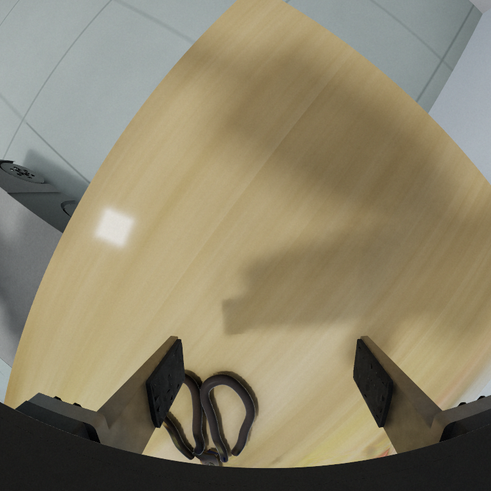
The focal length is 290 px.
As seen by the hand camera, should the hand move up or down to line up on the scissors? Use a full sentence. Answer: To be aimed dead at the scissors, I should move in my camera view down.
If you want to line up with the scissors, is it a left or a right move? Use a full sentence. Answer: The side of the gripper that the scissors is on is the left.
Give the depth of the scissors relative to the camera. Use a full sentence. Answer: The scissors appears at a camera distance of 6.8 inches.
I want to touch the spot at 212,451. How should I move, in my own frame? Use a full sentence. Answer: The three-part move needed to put the fingertips on the spot at 212,451 is 1.8 inches left, 4.8 inches down and 2.0 inches forward.
What's the along-axis gap between the gripper tips and the spot at 392,446? Use a full sentence. Answer: Along where the gripper points, the separation between its tips and the spot at 392,446 is 2.4 inches.
Determine the left-right offset of the spot at 202,449 from the fingertips. Use a full sentence. Answer: Seen from the wrist camera, the spot at 202,449 is offset from the fingertips by 2.1 inches left.
You're looking through the wrist camera. How would you move to aim straight at the spot at 392,446? Use a full sentence. Answer: The end effector points straight at the spot at 392,446 after shifting 4.5 inches right and 5.6 inches down.
How far does the hand need to go straight ahead to be even with the spot at 202,449? Use a full sentence. Answer: In the gripper's forward direction, the gap from the tips to the spot at 202,449 measures 1.7 inches.
